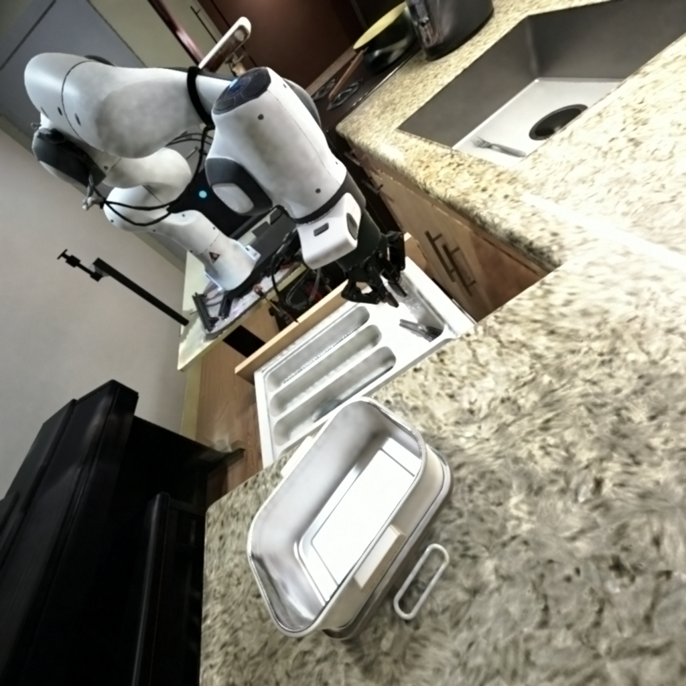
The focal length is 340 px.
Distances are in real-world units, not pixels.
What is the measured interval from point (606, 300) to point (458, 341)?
0.146 m

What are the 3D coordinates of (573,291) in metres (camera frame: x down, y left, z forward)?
(-0.055, -0.243, 0.355)

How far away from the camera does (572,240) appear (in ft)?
1.279

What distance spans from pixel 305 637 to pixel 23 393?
1834 millimetres

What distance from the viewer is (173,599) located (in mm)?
1417

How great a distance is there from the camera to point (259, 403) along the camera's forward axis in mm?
674

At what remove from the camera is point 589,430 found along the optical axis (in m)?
0.280

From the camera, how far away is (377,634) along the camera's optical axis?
0.936ft

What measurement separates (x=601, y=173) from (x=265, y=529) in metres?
0.569

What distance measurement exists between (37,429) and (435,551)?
1843 mm

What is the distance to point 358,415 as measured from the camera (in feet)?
1.185

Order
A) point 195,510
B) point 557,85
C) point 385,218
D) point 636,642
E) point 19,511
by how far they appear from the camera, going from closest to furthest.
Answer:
point 636,642 < point 557,85 < point 19,511 < point 195,510 < point 385,218

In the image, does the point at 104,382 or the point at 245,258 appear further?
the point at 104,382

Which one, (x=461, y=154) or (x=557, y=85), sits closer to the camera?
(x=461, y=154)

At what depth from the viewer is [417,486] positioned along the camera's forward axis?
273mm

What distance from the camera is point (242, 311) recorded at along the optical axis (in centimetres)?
105.5

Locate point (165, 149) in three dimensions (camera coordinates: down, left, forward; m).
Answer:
(-0.500, 0.459, 0.873)
